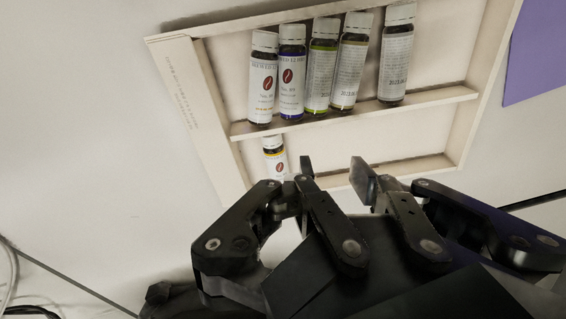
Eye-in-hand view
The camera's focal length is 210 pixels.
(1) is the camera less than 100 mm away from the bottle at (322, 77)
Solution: No.
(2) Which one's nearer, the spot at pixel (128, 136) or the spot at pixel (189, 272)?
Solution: spot at pixel (128, 136)
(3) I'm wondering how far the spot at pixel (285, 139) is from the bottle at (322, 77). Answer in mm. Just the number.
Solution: 81
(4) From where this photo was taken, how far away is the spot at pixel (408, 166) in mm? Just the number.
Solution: 255
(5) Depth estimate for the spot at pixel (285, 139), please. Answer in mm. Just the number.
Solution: 238
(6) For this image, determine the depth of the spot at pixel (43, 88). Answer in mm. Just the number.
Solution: 199
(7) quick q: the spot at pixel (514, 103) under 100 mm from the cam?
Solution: No.
